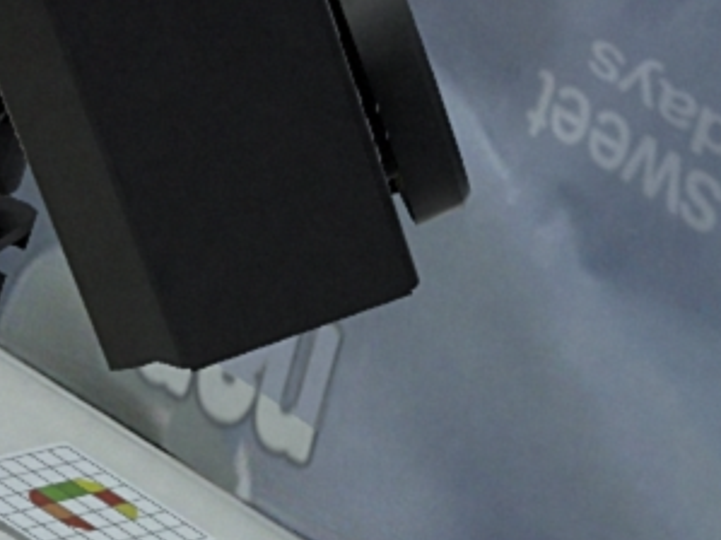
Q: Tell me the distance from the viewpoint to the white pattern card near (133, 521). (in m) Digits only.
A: 2.01
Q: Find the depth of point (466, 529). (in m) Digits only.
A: 2.01
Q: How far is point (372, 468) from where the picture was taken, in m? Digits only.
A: 2.03
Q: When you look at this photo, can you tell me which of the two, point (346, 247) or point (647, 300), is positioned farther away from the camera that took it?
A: point (647, 300)
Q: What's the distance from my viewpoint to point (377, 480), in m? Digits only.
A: 2.03
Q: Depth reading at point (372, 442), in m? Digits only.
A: 2.02
